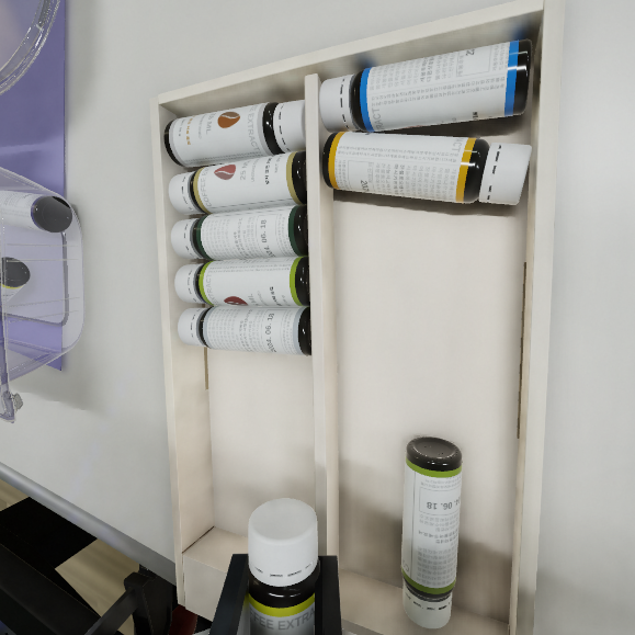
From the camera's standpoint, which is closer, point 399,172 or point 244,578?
point 244,578

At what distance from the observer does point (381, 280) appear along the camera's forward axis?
182 mm

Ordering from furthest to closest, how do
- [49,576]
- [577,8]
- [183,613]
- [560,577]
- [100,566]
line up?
1. [100,566]
2. [49,576]
3. [183,613]
4. [560,577]
5. [577,8]

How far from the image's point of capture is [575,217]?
14.8 cm

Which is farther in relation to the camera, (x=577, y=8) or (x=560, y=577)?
(x=560, y=577)

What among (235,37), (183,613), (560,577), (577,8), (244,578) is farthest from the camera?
(183,613)

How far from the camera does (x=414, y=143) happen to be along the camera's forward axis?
0.146 m

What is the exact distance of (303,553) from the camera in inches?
4.46

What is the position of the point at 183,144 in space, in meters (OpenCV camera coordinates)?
(-0.066, -0.086, 0.190)

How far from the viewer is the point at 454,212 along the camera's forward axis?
0.539ft

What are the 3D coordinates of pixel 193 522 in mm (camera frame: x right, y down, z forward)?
(-73, 121, 232)

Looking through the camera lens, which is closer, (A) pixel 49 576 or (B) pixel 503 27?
(B) pixel 503 27

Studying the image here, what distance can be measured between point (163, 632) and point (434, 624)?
1.000 feet

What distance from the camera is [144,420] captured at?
0.871 feet

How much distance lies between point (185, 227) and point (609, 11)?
7.64 inches

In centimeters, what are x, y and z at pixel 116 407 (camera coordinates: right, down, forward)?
(-14.2, 6.3, 27.6)

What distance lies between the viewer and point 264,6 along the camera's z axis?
189 mm

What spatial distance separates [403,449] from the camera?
0.619 ft

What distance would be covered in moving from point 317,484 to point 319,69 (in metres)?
0.182

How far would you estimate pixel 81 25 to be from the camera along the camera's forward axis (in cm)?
24.2

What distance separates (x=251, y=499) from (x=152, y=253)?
16.1 cm

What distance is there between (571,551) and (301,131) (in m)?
0.212

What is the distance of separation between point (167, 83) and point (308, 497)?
9.73 inches
